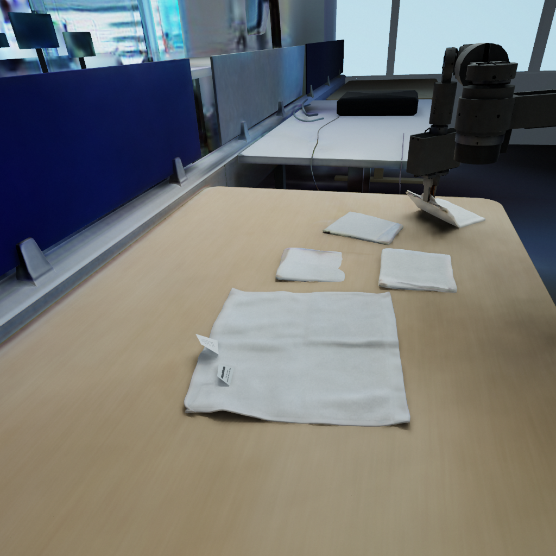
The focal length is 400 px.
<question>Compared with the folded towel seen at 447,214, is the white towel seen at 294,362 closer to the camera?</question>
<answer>Yes</answer>
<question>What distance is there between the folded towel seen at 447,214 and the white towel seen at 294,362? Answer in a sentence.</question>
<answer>The 3D distance between the folded towel seen at 447,214 and the white towel seen at 294,362 comes to 58.1 cm.</answer>
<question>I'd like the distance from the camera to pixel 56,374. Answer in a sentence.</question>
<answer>The image puts pixel 56,374 at a depth of 61.2 cm.</answer>
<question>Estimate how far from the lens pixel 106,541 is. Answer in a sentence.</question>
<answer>The estimated depth of pixel 106,541 from the camera is 40.1 cm.</answer>
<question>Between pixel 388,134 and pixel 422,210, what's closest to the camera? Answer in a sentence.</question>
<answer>Weighing pixel 388,134 against pixel 422,210 for camera distance, the nearer is pixel 422,210.</answer>
